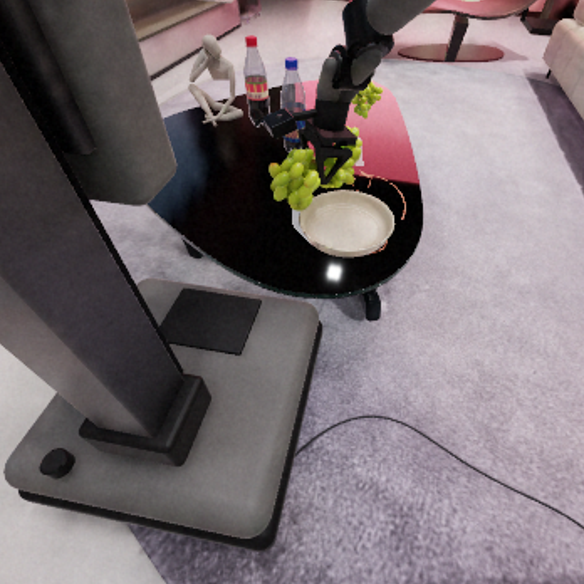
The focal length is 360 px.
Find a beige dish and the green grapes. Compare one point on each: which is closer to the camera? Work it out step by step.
Beige dish: at (326, 219), depth: about 78.5 cm
Green grapes: at (289, 180), depth: about 60.5 cm
Depths: 60.5 < 78.5
Closer: green grapes
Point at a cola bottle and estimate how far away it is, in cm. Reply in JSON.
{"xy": [255, 61], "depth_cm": 96.1}
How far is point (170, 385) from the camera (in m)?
0.576
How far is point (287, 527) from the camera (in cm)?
70.5
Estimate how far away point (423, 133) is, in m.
1.936
